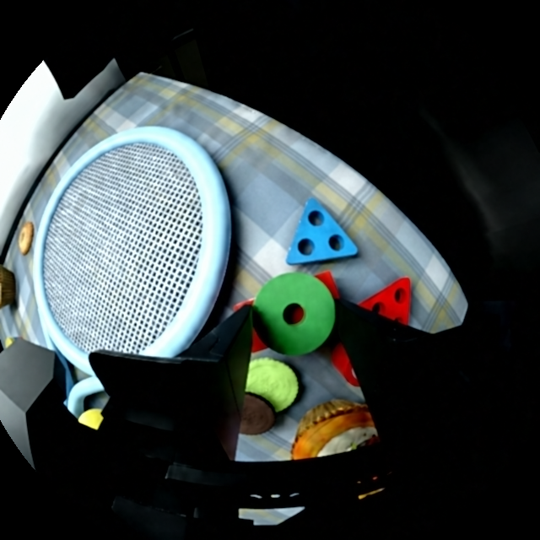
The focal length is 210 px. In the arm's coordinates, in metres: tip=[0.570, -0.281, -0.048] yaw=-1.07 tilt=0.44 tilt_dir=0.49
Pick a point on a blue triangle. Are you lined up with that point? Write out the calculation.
Blue triangle: at (348, 246)
Where the gripper would land: (289, 309)
Offset right in the picture ≈ 0.046 m
Offset up in the picture ≈ 0.039 m
Picture right, in the arm's axes = (cos(yaw), sin(yaw)) = (cos(-1.07), sin(-1.07)) = (0.480, -0.877)
Picture up, in the arm's axes = (-sin(yaw), cos(yaw)) = (0.877, 0.480)
Move = offset right × picture right + offset up × picture up = 0.046 × (0.480, -0.877) + 0.039 × (0.877, 0.480) = (0.056, -0.022) m
Goal = tip + move = (0.570, -0.281) + (0.056, -0.022) = (0.626, -0.303) m
Distance to move = √(0.056² + (-0.022)²) = 0.060 m
Lined up (within 0.02 m)? 0.060 ≥ 0.02, so no
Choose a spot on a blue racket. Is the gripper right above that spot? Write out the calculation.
Blue racket: at (218, 214)
Where the gripper would land: (289, 309)
Offset right in the picture ≈ -0.041 m
Offset up in the picture ≈ 0.061 m
Picture right, in the arm's axes = (cos(yaw), sin(yaw)) = (cos(-1.07), sin(-1.07)) = (0.480, -0.877)
Picture up, in the arm's axes = (-sin(yaw), cos(yaw)) = (0.877, 0.480)
Move = offset right × picture right + offset up × picture up = -0.041 × (0.480, -0.877) + 0.061 × (0.877, 0.480) = (0.034, 0.065) m
Goal = tip + move = (0.570, -0.281) + (0.034, 0.065) = (0.604, -0.216) m
Distance to move = √(0.034² + 0.065²) = 0.073 m
Lined up (within 0.02 m)? 0.073 ≥ 0.02, so no
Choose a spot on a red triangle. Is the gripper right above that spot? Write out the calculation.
Red triangle: at (390, 309)
Where the gripper would land: (289, 309)
Offset right in the picture ≈ 0.078 m
Offset up in the picture ≈ -0.008 m
Picture right, in the arm's axes = (cos(yaw), sin(yaw)) = (cos(-1.07), sin(-1.07)) = (0.480, -0.877)
Picture up, in the arm's axes = (-sin(yaw), cos(yaw)) = (0.877, 0.480)
Move = offset right × picture right + offset up × picture up = 0.078 × (0.480, -0.877) + (-0.008) × (0.877, 0.480) = (0.030, -0.072) m
Goal = tip + move = (0.570, -0.281) + (0.030, -0.072) = (0.600, -0.353) m
Distance to move = √(0.030² + (-0.072)²) = 0.078 m
Lined up (within 0.02 m)? 0.078 ≥ 0.02, so no
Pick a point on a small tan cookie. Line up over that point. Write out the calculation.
Small tan cookie: at (30, 236)
Where the gripper would land: (289, 309)
Offset right in the picture ≈ -0.309 m
Offset up in the picture ≈ 0.080 m
Picture right, in the arm's axes = (cos(yaw), sin(yaw)) = (cos(-1.07), sin(-1.07)) = (0.480, -0.877)
Picture up, in the arm's axes = (-sin(yaw), cos(yaw)) = (0.877, 0.480)
Move = offset right × picture right + offset up × picture up = -0.309 × (0.480, -0.877) + 0.080 × (0.877, 0.480) = (-0.078, 0.309) m
Goal = tip + move = (0.570, -0.281) + (-0.078, 0.309) = (0.492, 0.028) m
Distance to move = √((-0.078)² + 0.309²) = 0.319 m
Lined up already (within 0.02 m)? 0.319 ≥ 0.02, so no
